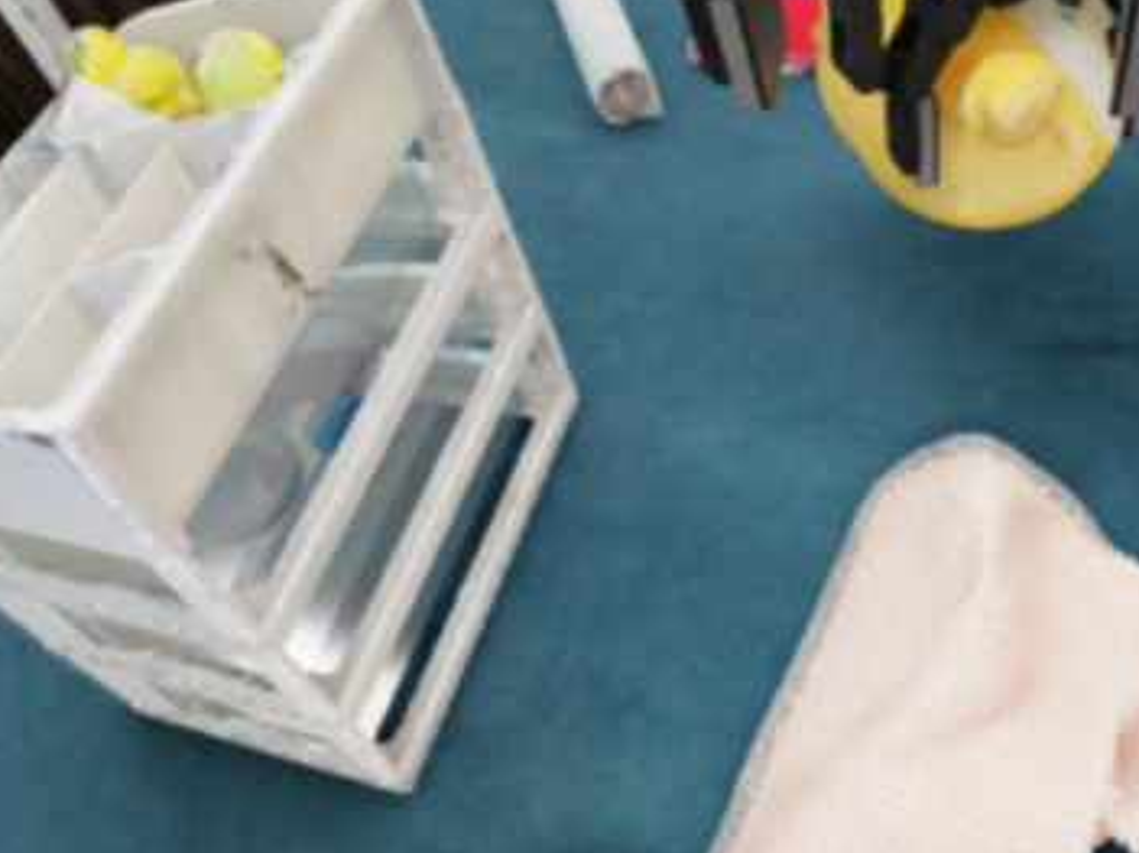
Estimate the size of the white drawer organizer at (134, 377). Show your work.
Physical span ≈ 27.0 cm
Opposite edges: (53, 657), (463, 99)
Span in pixels = √((463 − 53)² + (657 − 99)²) = 692 px
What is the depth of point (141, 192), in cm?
38.3
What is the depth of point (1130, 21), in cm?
20.8
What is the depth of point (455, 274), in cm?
46.7
